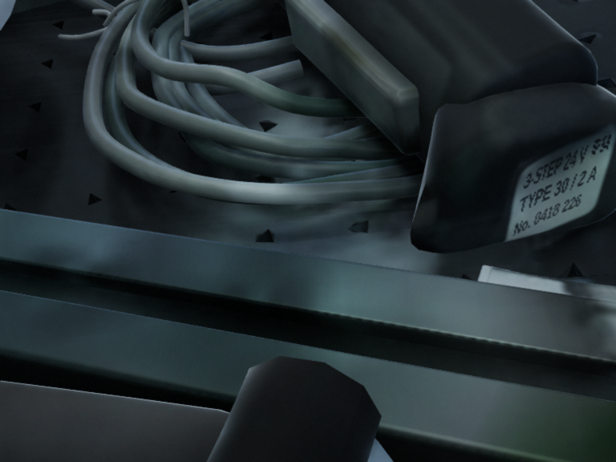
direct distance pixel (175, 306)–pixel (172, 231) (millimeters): 70
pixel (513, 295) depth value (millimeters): 210
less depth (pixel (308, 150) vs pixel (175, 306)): pixel (175, 306)
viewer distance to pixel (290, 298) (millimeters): 217
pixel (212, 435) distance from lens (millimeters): 185
